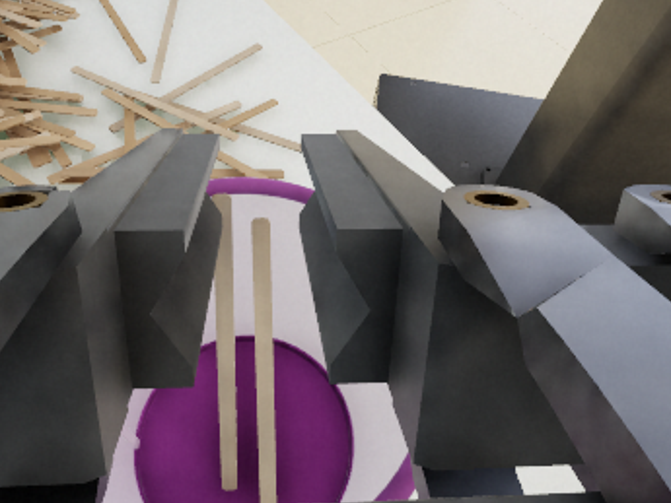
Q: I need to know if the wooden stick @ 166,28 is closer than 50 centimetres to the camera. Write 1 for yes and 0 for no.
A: 1
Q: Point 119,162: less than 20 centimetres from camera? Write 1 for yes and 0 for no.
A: 1
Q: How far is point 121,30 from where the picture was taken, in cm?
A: 30.8 centimetres
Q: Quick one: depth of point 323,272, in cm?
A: 8.3 centimetres
